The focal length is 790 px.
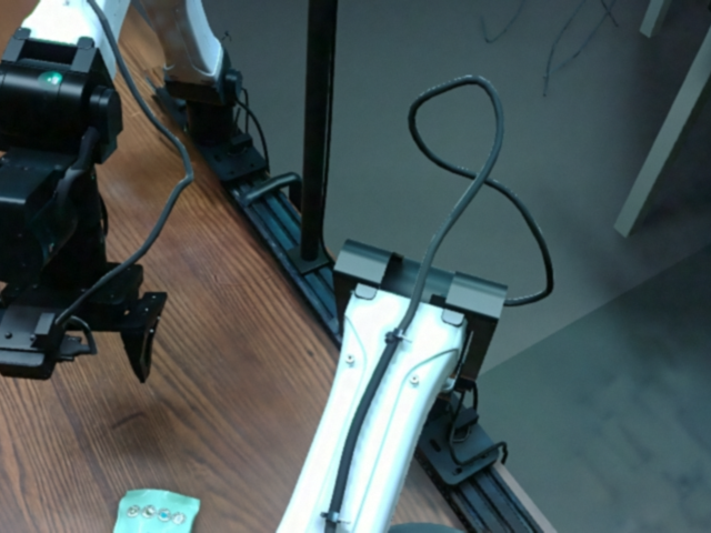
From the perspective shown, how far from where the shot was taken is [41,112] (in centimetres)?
57.8

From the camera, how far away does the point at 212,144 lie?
42.66 inches

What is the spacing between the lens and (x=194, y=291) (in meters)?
0.973

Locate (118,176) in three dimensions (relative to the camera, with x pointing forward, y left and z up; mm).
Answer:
(1094, 326, 125)

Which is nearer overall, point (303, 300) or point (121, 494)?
point (121, 494)

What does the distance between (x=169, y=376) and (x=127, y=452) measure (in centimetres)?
9.8

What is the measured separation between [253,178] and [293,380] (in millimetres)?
315

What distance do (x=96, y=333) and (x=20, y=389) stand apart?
0.330 ft

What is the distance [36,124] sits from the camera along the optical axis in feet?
1.918

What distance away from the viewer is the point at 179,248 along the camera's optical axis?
101.6cm

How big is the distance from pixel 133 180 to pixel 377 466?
0.811 metres

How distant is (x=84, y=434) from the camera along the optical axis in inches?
33.18

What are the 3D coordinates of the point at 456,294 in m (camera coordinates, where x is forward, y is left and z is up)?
(0.407, -0.052, -0.015)

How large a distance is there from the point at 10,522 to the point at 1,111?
16.57 inches

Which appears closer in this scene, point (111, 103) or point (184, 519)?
point (111, 103)

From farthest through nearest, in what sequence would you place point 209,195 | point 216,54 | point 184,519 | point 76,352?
point 209,195, point 216,54, point 184,519, point 76,352

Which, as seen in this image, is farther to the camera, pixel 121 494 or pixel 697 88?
pixel 697 88

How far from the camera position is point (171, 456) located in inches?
32.75

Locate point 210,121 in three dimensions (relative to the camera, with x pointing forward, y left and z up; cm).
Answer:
(105.7, 19.3, 19.3)

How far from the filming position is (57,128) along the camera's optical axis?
58.4 cm

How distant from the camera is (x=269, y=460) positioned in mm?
835

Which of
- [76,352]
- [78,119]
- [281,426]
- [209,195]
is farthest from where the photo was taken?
[209,195]

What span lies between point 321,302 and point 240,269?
120 mm
